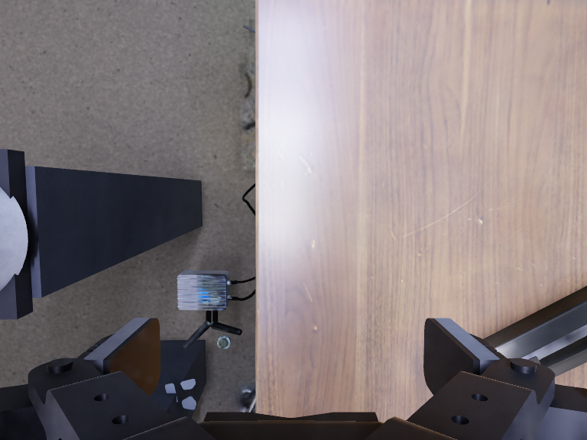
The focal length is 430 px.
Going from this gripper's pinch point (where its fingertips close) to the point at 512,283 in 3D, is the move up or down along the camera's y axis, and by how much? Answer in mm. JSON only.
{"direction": "down", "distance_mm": 27}

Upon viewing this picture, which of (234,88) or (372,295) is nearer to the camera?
(372,295)

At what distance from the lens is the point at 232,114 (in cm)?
130.1

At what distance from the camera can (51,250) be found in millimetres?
478

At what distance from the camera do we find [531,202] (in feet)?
1.494

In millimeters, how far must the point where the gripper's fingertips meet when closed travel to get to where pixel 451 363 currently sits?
52

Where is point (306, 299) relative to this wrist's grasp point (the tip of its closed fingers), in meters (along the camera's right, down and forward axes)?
(0.014, 0.045, 0.316)

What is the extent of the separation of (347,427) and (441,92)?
0.435 m

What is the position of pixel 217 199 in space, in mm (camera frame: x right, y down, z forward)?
(-234, -62, 1320)

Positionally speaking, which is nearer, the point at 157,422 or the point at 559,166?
the point at 157,422

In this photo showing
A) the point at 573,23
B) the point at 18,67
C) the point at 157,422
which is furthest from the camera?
the point at 18,67

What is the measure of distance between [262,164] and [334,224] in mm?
98

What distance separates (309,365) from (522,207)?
285 mm

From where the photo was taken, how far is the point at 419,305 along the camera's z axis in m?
0.462

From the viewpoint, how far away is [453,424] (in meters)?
0.062

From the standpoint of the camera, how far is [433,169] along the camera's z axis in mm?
451

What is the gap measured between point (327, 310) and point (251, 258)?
0.890m

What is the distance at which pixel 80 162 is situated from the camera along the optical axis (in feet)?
4.284

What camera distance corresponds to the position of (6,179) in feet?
1.383

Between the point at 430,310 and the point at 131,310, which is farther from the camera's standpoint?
the point at 131,310

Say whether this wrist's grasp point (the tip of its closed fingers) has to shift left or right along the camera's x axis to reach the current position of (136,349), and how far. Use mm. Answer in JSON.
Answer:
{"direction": "left", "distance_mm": 43}

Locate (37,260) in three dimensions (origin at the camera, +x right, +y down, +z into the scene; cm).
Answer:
(-27.2, 4.3, 45.5)

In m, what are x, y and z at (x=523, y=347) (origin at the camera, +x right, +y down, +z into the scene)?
(0.233, 0.130, 0.434)

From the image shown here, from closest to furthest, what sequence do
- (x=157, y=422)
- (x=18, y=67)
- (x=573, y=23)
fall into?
1. (x=157, y=422)
2. (x=573, y=23)
3. (x=18, y=67)

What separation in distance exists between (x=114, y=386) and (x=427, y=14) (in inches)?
18.44

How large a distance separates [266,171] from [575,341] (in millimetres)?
372

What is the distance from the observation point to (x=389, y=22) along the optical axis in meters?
0.440
